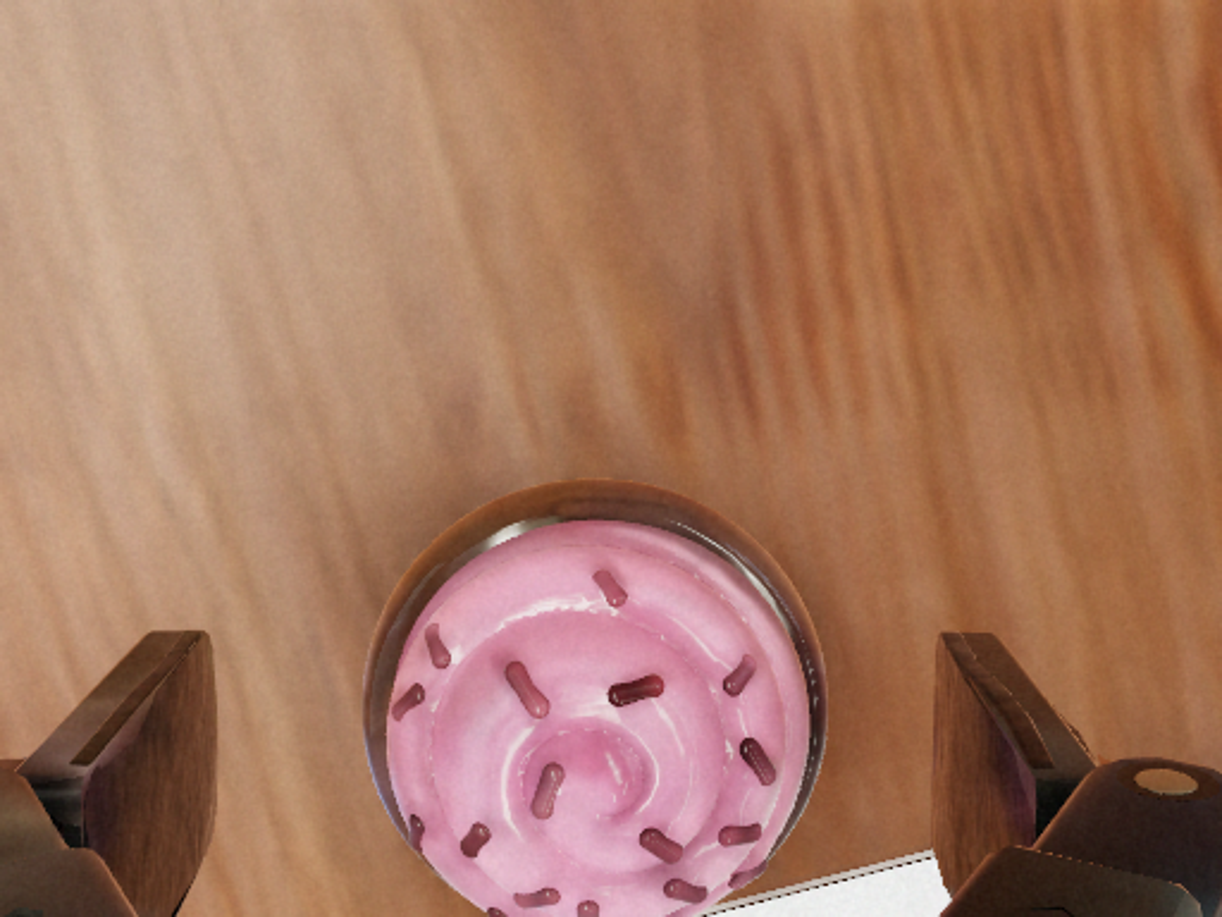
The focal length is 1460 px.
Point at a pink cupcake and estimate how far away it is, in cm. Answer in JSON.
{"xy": [523, 743], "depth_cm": 13.6}
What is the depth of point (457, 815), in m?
0.140
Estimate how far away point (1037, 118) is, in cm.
17.3
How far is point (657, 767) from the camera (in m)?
0.136
